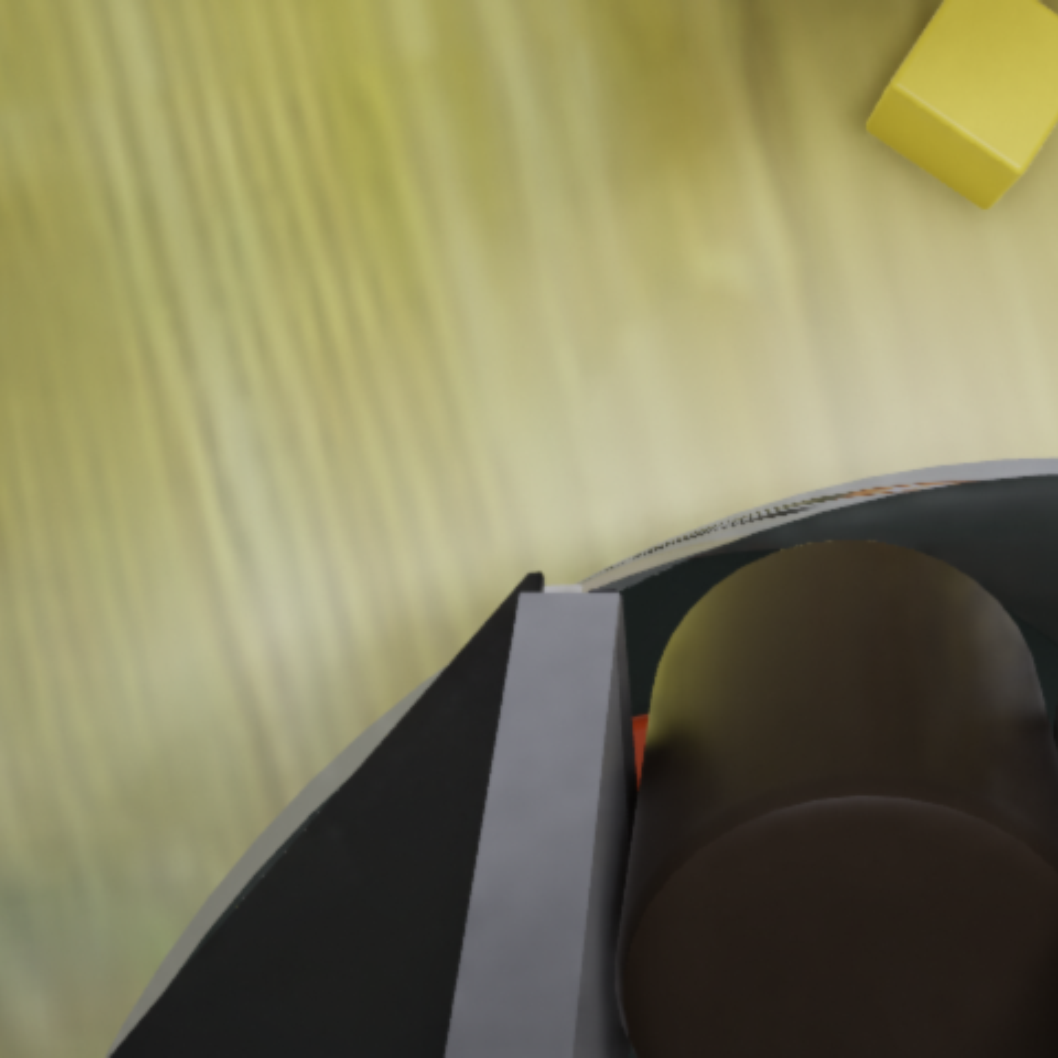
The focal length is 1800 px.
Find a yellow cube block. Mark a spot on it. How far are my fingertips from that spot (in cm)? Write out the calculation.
Where the fingertips would meet: pixel (843, 746), depth ≈ 11.7 cm
Yellow cube block: pixel (944, 102), depth ≈ 34.3 cm
Ahead = object depth - fingertip depth = 34.3 - 11.7 = 22.6 cm
Right of the fingertips ≈ 2.7 cm
Down from the fingertips ≈ -9.5 cm
Distance = √(ahead² + right² + down²) = √(22.6² + 2.7² + (-9.5)²) = 24.7 cm
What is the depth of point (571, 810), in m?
0.096
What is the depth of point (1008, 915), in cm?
9.8
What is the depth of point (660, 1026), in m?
0.101
